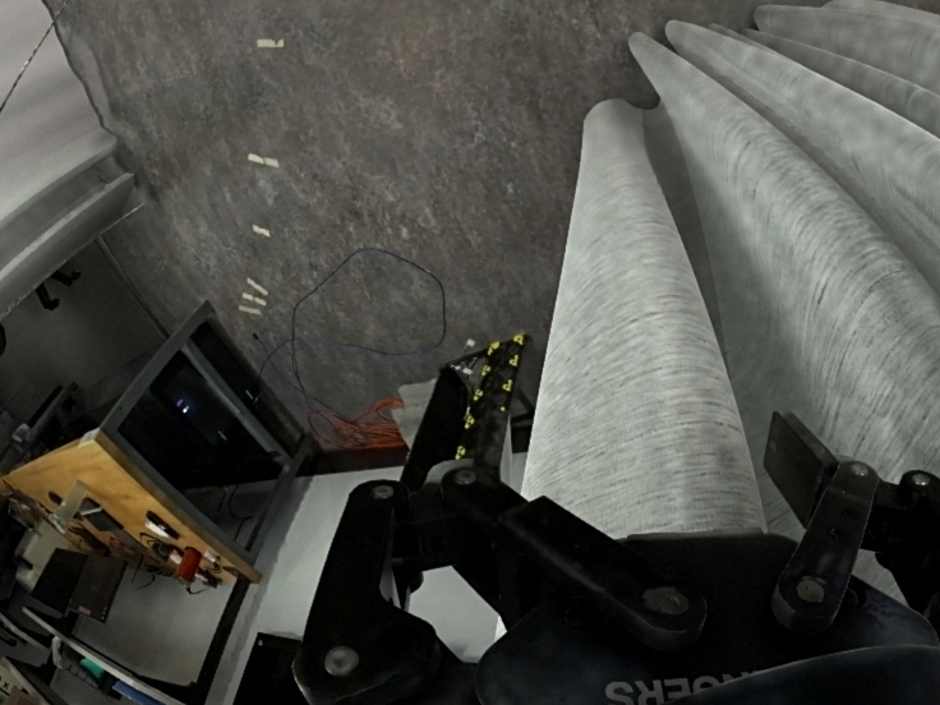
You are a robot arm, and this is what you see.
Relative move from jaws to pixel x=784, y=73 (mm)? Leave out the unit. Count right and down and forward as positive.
(+162, -193, +249)

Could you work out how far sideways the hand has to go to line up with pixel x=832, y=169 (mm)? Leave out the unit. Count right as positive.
+188

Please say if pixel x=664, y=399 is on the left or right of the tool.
right

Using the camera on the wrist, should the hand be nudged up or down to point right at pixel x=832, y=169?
up

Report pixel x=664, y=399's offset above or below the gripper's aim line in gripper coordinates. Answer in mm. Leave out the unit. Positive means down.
+17

